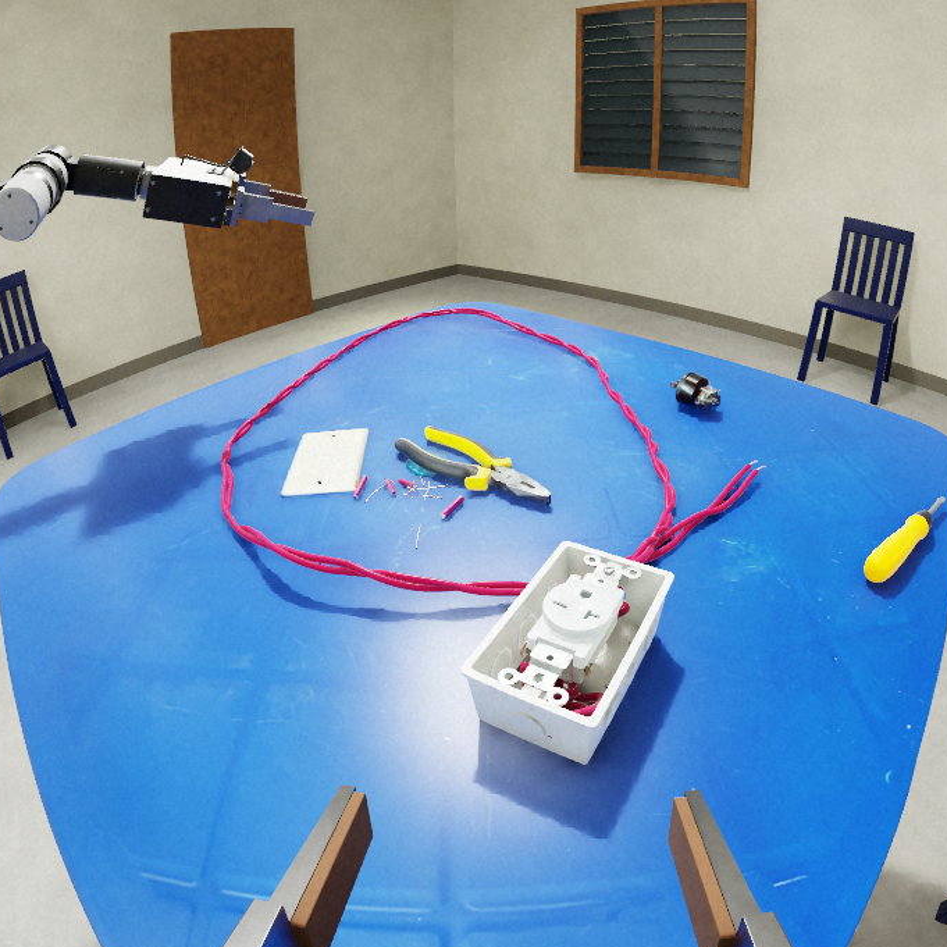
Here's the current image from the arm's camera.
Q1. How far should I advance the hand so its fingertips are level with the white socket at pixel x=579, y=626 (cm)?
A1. 14.2 centimetres

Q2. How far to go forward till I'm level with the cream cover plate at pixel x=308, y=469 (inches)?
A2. 14.5 inches

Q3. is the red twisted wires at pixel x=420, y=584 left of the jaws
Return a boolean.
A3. true

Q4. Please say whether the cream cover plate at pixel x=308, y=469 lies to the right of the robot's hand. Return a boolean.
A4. false

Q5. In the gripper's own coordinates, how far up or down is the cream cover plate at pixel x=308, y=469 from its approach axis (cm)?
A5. up by 5.3 centimetres

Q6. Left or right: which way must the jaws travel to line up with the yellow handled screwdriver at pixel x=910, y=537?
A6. right

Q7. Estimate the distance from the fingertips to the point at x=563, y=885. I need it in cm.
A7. 12.0 centimetres

